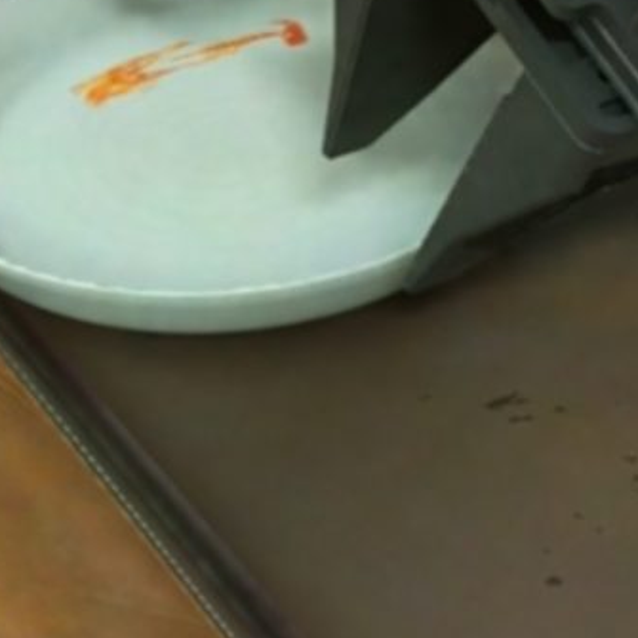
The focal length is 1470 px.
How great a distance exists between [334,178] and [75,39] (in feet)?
0.377

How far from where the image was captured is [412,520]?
1.022ft

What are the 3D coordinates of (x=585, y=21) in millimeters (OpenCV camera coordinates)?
(44, -49, 242)

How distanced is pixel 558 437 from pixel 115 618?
0.343ft

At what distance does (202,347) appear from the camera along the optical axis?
35.5 cm

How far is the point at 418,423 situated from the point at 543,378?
0.033 metres

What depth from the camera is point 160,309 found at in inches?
13.31

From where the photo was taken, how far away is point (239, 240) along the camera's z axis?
0.380 m

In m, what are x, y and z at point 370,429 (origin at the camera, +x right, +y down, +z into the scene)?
(0.011, 0.025, 0.332)

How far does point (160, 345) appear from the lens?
14.01 inches

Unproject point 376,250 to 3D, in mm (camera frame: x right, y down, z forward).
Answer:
(14, -18, 375)

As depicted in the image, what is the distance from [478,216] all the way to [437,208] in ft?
0.356

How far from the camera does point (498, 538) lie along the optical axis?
0.307 metres

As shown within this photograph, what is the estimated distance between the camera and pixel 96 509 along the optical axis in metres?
0.320

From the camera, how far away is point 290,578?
0.987ft

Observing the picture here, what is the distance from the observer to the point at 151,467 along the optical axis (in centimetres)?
32.5
